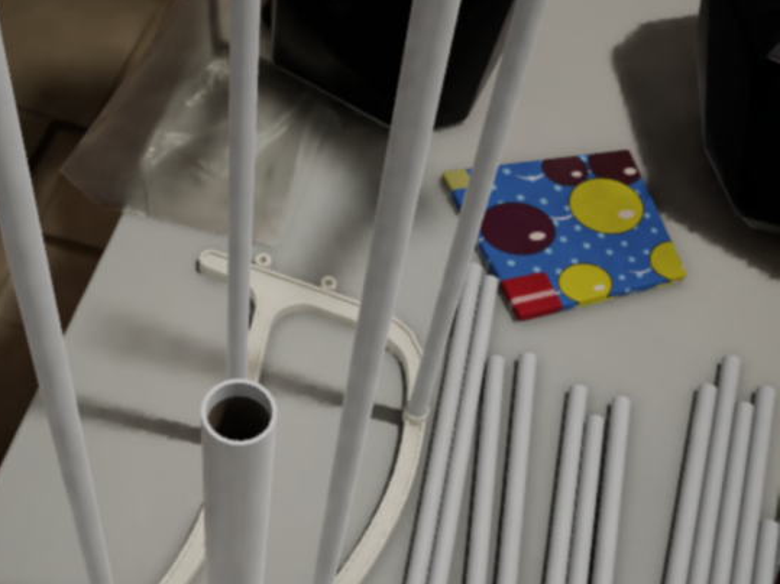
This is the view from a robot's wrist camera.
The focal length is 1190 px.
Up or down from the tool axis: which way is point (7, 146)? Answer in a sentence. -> Shift down.
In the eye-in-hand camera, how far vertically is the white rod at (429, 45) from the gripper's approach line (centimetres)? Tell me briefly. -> Approximately 0.8 cm up.
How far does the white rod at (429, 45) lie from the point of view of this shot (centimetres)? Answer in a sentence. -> Its depth is about 29.0 cm.
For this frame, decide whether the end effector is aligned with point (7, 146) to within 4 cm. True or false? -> false
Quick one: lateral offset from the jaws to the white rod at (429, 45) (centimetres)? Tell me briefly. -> Looks like 4.7 cm right.
